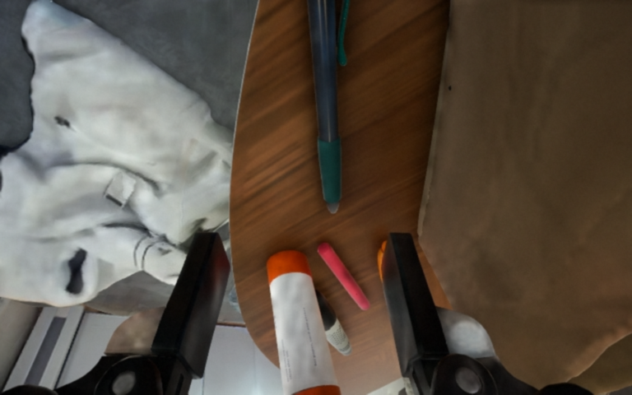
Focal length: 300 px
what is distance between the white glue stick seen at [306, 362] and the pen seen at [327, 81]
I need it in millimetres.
128 millimetres
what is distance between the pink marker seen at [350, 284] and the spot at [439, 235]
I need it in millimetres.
82 millimetres
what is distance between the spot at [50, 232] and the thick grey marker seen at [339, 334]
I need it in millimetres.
694 millimetres
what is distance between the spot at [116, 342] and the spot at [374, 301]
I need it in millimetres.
224 millimetres
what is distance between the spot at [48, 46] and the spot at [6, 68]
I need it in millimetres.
115 millimetres
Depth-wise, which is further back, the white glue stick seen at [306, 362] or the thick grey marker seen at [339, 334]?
The thick grey marker
